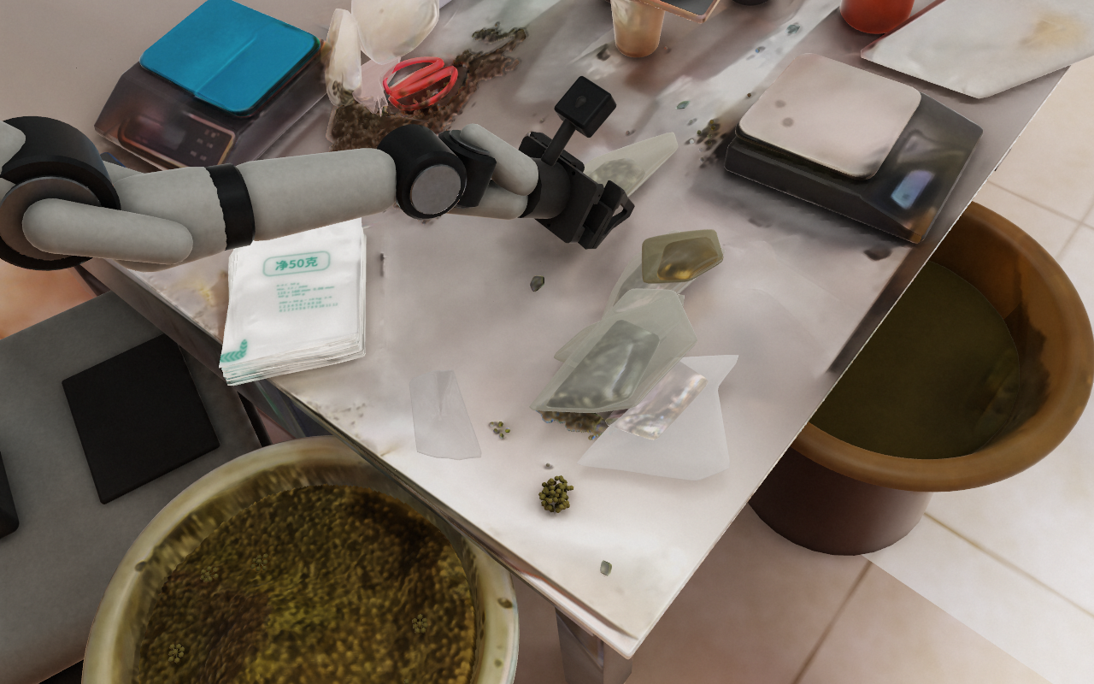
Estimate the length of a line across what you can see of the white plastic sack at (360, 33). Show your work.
Physical size ≈ 9.1 cm
Edge pixels: (332, 16), (400, 57)
Size in the image = √((400 − 332)² + (57 − 16)²) = 79 px
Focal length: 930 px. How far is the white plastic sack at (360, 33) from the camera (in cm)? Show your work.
Distance from the camera = focal length × physical size / size in the image = 930 × 9.1 / 79 = 107.1 cm
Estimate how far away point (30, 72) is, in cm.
115.9
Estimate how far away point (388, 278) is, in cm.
95.0
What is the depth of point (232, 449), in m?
1.135
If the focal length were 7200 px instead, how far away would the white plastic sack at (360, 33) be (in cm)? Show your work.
Distance from the camera = focal length × physical size / size in the image = 7200 × 9.1 / 79 = 829.4 cm
